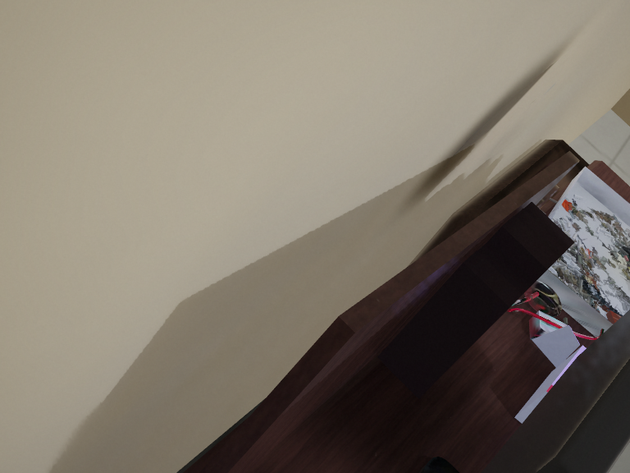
Estimate the distance from the camera to the spot at (456, 319). Reply in plain English.

Approximately 1.39 m.

What's the additional depth of the black upright box at pixel (436, 335) compared with the spot at (500, 467)? Reply in plain English.

The black upright box at pixel (436, 335) is farther by 0.27 m.

Give an estimate of the distance between the black upright box at pixel (436, 335) and the spot at (500, 467). Reply in plain English.

Estimated: 0.29 m.

What's the range from the camera to the spot at (527, 461)? Reply in plain English.

The depth is 1.01 m.

Work out how far the spot at (444, 463) is from the camera's viewpoint. Reply in plain English.

Its depth is about 1.41 m.

How far is the spot at (567, 307) from me, looking through this camera? Reply in plain English.

Roughly 1.72 m from the viewpoint.

Distance between the spot at (456, 319) and the spot at (444, 463) please
Reply in plain English.

~0.18 m

